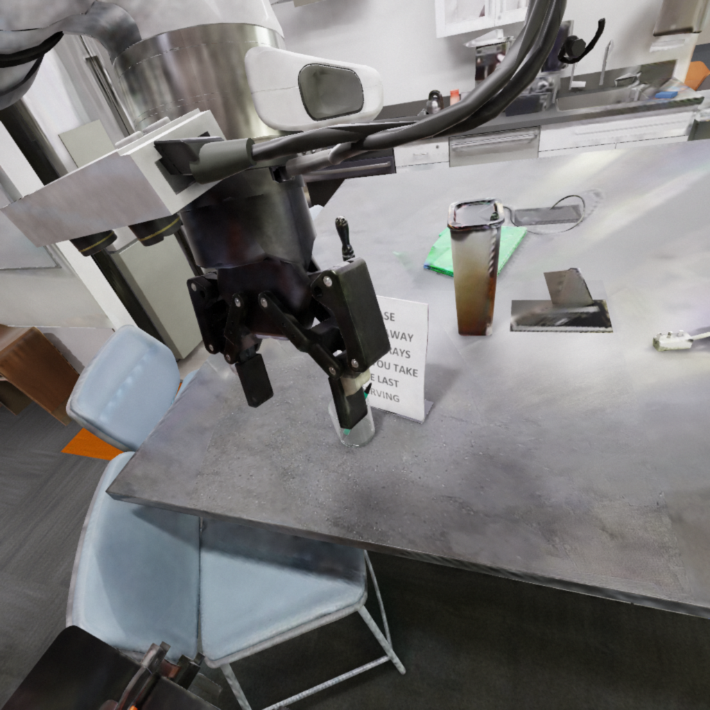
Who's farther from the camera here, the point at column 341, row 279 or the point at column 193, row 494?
the point at column 193, row 494
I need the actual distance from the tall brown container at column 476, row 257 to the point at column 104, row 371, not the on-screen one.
122.9 cm
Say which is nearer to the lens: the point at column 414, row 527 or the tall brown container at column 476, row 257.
the point at column 414, row 527
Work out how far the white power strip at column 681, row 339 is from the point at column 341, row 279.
92.9 cm
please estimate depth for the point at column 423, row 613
143.6 cm
